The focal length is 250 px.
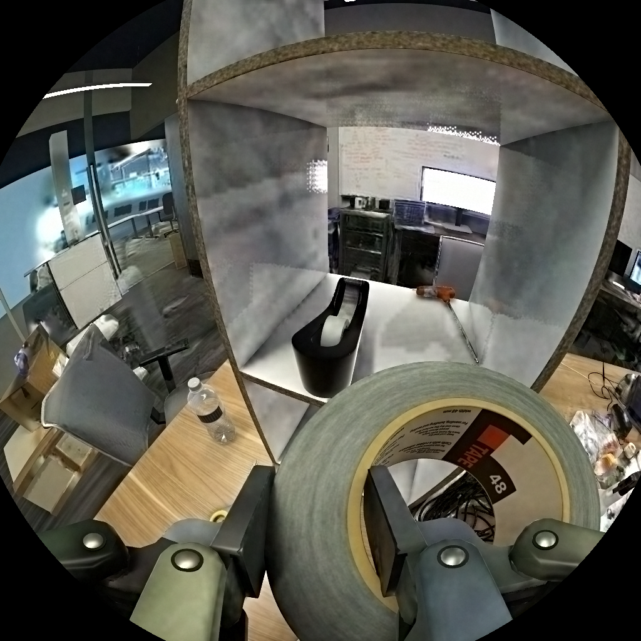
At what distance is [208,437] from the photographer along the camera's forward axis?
51.0 centimetres

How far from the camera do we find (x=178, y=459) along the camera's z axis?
1.483 feet

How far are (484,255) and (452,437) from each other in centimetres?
36.0

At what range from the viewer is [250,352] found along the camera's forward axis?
0.297 meters

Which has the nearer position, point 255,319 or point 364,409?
point 364,409

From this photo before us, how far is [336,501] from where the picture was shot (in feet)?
0.178

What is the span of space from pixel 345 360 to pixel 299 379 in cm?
8.2

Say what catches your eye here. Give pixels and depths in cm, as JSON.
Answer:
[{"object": "hex key", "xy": [444, 292], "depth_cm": 39.9}, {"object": "clear plastic bottle", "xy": [199, 404], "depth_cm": 40.6}]

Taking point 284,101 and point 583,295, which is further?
point 284,101

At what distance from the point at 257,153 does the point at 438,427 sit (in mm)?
280

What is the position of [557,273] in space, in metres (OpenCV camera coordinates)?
(0.179, -0.035, 0.121)

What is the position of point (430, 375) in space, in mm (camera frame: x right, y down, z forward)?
(46, 23, 94)

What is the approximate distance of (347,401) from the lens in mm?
84

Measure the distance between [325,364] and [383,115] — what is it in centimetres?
30.0

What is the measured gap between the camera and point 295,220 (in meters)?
0.325

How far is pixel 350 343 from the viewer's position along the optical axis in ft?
0.744

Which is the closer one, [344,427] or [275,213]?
[344,427]

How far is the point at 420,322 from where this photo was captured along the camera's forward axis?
0.355m
